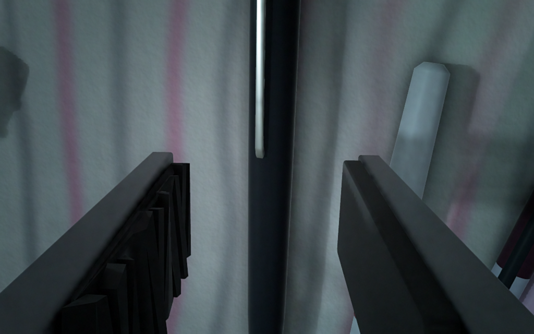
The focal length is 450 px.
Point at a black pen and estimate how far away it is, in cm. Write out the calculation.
Pixel: (275, 215)
Edges: (247, 166), (292, 167)
Apparent span = sqrt((292 - 247)**2 + (167 - 166)**2) = 45 px
True span ~ 1.2 cm
Depth = focal length * true span / apparent span = 450 * 1.2 / 45 = 12.0 cm
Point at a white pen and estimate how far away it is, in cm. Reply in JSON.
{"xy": [416, 112], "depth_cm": 11.6}
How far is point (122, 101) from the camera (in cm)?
12.6
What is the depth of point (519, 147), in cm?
12.9
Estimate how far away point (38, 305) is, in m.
0.04
